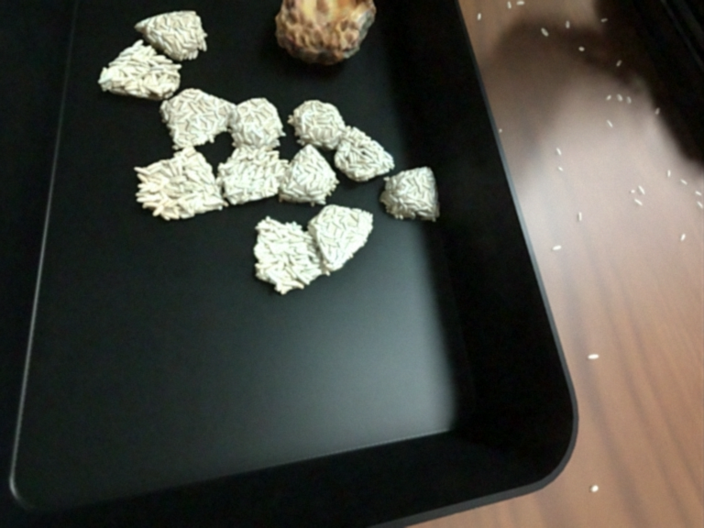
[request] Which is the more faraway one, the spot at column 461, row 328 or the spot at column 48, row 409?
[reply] The spot at column 461, row 328
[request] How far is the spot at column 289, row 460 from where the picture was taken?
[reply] 4.7 in
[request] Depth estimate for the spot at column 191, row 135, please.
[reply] 5.6 in
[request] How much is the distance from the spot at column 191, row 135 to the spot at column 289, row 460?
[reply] 5.5 in
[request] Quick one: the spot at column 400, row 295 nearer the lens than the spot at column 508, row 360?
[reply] No
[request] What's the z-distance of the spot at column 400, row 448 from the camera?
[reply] 4.8 in
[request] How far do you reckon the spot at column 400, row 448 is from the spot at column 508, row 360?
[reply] 2.1 in
